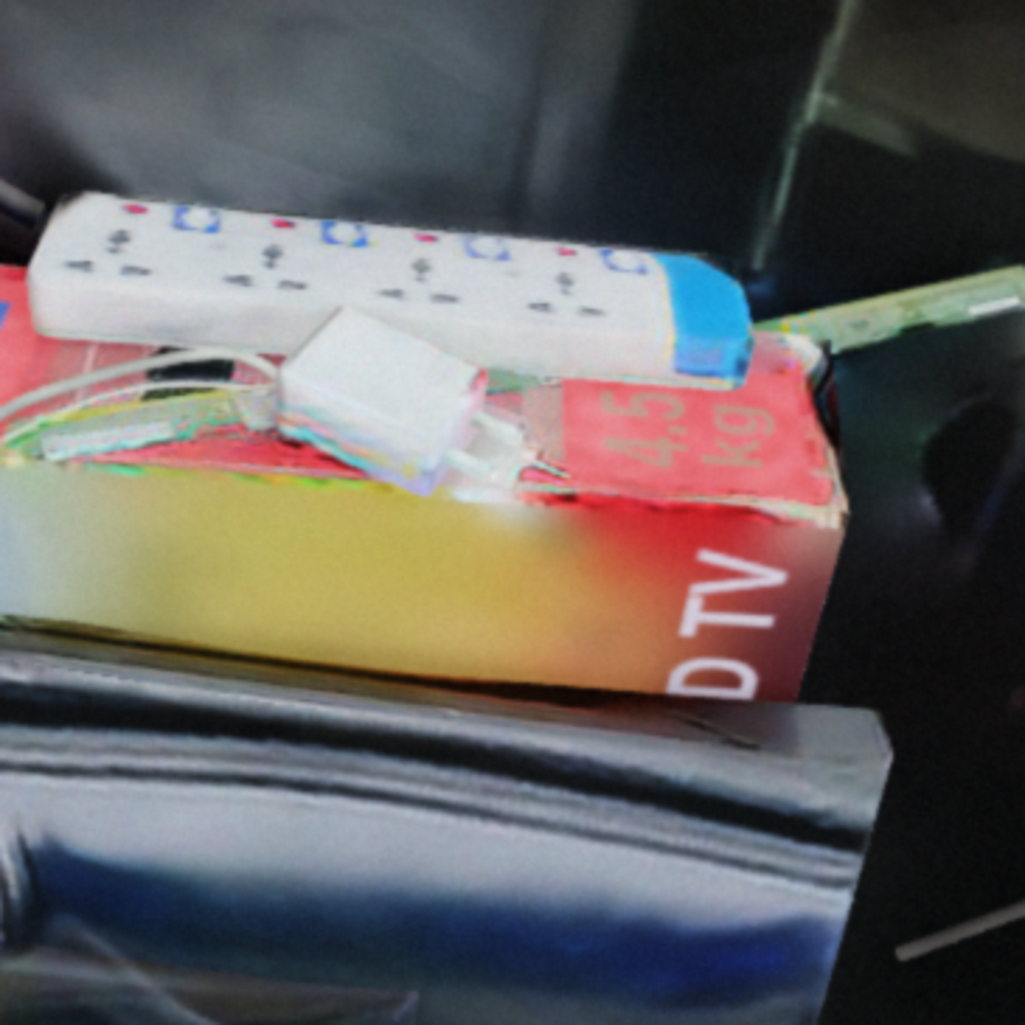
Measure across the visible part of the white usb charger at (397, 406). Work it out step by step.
Physical size ≈ 7.1 cm
Edges: (286, 356), (471, 440)
Size in pixels = sqrt((471 - 286)^2 + (440 - 356)^2) = 203 px
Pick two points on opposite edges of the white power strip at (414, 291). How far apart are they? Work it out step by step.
Physical size ≈ 27.1 cm
Edges: (31, 261), (749, 318)
Size in pixels = sqrt((749 - 31)^2 + (318 - 261)^2) = 720 px
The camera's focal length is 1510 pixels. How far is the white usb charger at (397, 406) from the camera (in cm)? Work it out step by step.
Distance from the camera = focal length * physical size / size in pixels = 1510 * 7.1 / 203 = 52.8 cm
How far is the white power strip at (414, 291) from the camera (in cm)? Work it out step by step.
Distance from the camera = focal length * physical size / size in pixels = 1510 * 27.1 / 720 = 56.8 cm
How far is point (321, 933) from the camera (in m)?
0.60
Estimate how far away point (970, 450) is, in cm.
75.3
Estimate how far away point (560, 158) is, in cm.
63.0
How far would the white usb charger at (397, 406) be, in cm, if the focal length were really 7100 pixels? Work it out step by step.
Distance from the camera = focal length * physical size / size in pixels = 7100 * 7.1 / 203 = 248.3 cm
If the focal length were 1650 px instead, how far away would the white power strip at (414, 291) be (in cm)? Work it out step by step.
Distance from the camera = focal length * physical size / size in pixels = 1650 * 27.1 / 720 = 62.1 cm
